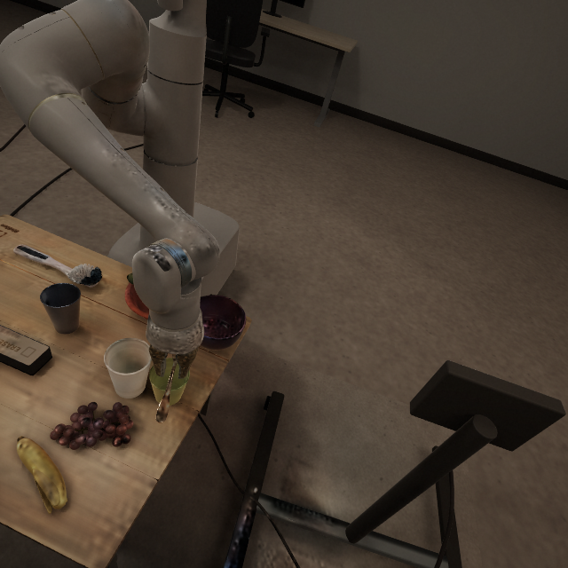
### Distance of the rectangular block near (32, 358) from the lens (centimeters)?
Around 73.8 cm.

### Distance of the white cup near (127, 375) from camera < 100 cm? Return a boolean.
True

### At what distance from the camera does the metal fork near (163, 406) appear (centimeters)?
Around 68.9 cm.

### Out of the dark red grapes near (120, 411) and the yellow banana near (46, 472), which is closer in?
The yellow banana.

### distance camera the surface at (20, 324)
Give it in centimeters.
Around 82.9 cm.

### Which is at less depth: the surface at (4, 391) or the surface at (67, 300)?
The surface at (4, 391).

